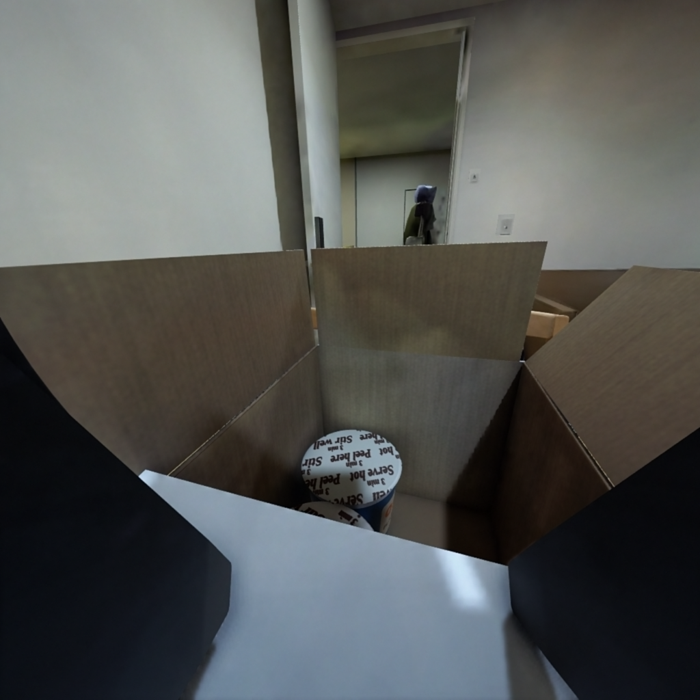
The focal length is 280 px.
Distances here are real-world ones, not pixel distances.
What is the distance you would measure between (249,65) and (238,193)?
57.6 cm

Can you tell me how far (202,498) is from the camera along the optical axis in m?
0.106

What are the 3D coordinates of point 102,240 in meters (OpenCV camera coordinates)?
(-0.600, -0.266, 0.673)

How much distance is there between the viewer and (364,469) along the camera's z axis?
0.261 meters

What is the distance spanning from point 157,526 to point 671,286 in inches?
9.87

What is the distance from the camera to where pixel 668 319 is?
0.477 ft

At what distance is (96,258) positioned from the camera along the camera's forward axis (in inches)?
26.00

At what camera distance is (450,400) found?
275mm

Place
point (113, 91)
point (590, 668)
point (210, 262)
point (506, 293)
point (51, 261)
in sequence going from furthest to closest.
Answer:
point (113, 91)
point (51, 261)
point (506, 293)
point (210, 262)
point (590, 668)

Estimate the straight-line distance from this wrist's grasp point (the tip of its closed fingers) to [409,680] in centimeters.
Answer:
1.9

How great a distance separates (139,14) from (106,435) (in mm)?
1206

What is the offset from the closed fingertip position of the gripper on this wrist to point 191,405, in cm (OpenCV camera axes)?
(-8.6, -3.4, 6.7)

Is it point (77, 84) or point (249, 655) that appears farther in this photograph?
point (77, 84)

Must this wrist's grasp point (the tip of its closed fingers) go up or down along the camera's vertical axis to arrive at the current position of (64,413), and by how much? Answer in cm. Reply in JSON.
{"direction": "up", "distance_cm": 5.5}

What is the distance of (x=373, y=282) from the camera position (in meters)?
0.253

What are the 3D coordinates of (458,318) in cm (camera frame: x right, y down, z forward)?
(9.5, -2.8, 24.4)

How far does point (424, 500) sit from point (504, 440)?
12.1cm

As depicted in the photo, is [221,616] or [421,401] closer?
[221,616]

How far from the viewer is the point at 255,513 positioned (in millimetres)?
100

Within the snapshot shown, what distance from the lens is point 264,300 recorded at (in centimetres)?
20.1

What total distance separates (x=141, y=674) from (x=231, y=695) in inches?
1.35

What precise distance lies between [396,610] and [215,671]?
46mm

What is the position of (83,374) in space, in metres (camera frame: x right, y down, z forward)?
(-0.093, 0.009, 0.097)

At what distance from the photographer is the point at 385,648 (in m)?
0.068

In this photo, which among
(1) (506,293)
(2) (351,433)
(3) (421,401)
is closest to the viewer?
(1) (506,293)

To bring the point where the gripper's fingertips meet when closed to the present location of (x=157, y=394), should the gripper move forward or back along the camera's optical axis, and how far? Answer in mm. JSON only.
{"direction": "forward", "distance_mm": 49}

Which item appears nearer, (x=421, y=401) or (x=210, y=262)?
(x=210, y=262)
